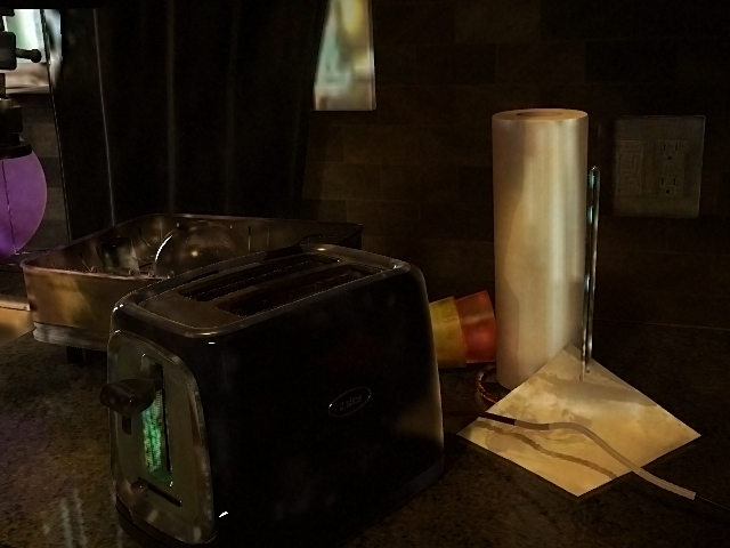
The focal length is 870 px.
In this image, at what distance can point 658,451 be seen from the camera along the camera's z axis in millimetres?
752

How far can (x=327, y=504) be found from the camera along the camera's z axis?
0.63 meters

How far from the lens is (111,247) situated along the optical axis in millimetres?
1020

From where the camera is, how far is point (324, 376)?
60.6 centimetres

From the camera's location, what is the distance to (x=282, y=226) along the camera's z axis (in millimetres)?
1109

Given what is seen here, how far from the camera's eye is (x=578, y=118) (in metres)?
0.76

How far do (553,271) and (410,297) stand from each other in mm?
197

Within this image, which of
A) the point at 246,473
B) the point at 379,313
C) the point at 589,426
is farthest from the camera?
the point at 589,426

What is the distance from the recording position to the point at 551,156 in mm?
766

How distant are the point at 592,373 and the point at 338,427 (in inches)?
12.10

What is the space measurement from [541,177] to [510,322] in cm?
15.0

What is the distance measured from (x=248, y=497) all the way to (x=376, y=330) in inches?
5.94

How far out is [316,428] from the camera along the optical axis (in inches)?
23.89

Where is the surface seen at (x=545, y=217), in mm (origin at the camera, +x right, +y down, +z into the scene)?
(164, -51, 786)

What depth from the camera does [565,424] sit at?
27.78 inches

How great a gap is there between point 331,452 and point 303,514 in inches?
1.83

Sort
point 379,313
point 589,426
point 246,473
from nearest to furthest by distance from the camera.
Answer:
1. point 246,473
2. point 379,313
3. point 589,426

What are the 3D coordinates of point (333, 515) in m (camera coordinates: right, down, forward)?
(-0.023, 0.176, 0.633)

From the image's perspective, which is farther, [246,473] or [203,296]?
[203,296]

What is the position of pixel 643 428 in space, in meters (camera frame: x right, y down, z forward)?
(0.251, 0.139, 0.781)

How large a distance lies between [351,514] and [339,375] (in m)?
0.11

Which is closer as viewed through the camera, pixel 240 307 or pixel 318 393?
pixel 318 393

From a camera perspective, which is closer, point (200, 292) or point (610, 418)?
point (200, 292)
